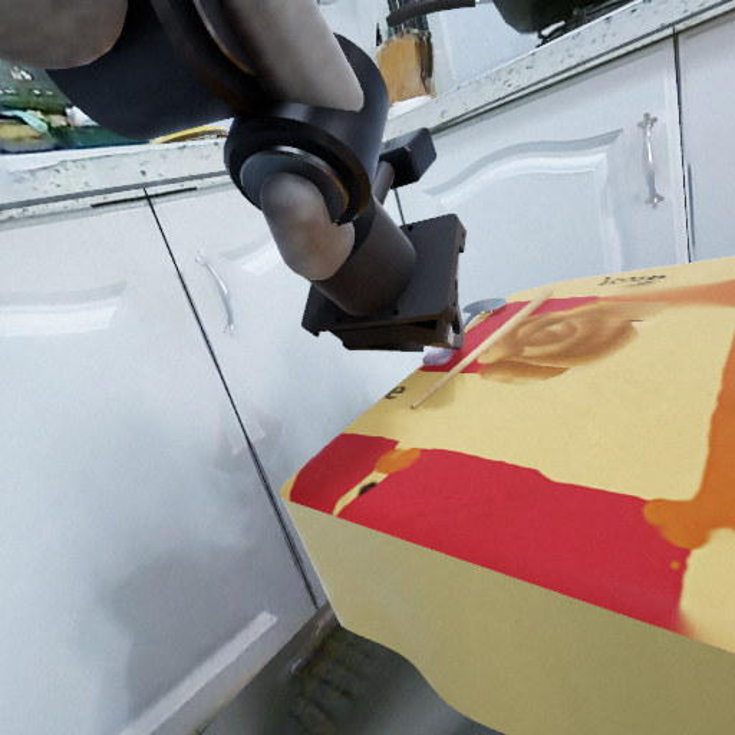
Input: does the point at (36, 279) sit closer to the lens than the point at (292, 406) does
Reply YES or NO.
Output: YES.
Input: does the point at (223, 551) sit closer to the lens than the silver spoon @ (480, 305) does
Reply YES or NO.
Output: NO.
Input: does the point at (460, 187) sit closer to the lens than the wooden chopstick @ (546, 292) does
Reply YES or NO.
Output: NO.
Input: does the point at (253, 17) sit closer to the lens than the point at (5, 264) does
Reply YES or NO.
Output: YES.
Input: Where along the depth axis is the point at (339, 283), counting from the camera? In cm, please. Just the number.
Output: 23.6
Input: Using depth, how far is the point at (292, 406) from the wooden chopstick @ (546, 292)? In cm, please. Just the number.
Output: 42.2
